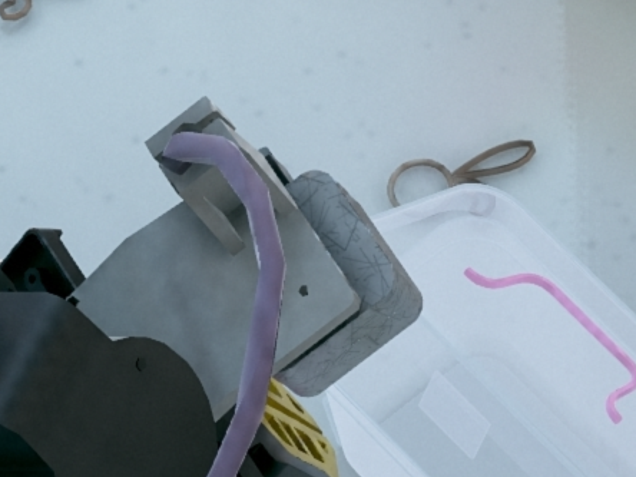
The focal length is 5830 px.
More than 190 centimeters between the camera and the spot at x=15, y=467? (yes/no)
no
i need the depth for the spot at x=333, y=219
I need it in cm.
146
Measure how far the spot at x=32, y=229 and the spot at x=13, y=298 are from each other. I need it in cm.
14
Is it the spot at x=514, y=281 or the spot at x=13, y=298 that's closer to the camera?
spot at x=13, y=298
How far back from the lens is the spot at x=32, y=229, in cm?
149
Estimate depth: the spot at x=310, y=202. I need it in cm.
146
